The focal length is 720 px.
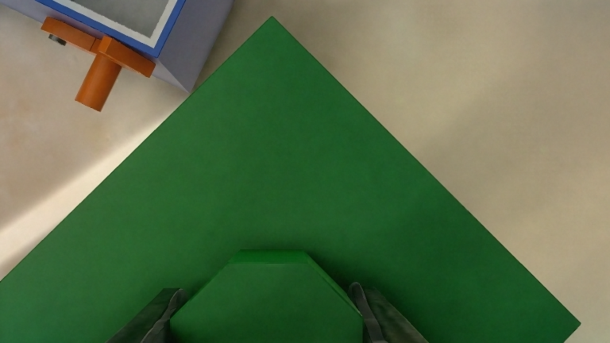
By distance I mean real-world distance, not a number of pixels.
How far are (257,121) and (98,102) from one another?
0.16m

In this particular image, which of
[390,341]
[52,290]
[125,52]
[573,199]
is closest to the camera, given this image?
[390,341]

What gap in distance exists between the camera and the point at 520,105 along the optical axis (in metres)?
0.37

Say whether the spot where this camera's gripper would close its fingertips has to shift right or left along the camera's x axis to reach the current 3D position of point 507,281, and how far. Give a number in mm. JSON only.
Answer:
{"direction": "right", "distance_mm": 50}

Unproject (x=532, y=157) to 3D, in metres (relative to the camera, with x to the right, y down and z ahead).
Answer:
(0.116, -0.007, 0.365)

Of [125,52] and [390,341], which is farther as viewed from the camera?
[125,52]

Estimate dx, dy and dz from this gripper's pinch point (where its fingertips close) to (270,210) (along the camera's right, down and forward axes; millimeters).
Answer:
(-1, -13, 13)

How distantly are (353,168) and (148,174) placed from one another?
44 millimetres

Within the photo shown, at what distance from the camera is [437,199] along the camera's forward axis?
0.506ft

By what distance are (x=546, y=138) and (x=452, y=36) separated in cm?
7.1

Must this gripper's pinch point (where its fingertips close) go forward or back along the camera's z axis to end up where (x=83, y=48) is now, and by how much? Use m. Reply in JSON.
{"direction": "forward", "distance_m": 0.159}

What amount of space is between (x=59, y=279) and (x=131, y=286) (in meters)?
0.01

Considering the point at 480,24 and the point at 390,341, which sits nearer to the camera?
the point at 390,341

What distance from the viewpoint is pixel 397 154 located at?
15.4 cm

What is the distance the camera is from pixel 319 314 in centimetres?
11.9

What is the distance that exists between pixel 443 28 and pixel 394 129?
5.8cm

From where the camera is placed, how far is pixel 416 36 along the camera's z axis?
367 mm

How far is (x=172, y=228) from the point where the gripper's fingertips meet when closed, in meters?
0.03

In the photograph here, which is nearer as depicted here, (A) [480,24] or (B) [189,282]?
(B) [189,282]

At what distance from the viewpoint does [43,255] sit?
0.496ft

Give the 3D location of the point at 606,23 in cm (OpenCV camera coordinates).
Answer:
(15.5, -7.6, 36.9)

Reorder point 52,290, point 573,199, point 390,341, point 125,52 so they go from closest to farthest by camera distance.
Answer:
1. point 390,341
2. point 52,290
3. point 125,52
4. point 573,199

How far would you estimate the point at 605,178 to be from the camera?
1.200 ft

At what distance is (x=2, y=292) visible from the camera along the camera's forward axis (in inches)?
5.93

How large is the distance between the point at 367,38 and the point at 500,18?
69 millimetres

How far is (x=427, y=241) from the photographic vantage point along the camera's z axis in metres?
0.15

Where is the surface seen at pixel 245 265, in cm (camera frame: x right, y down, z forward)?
(-1.0, 1.6, 11.9)
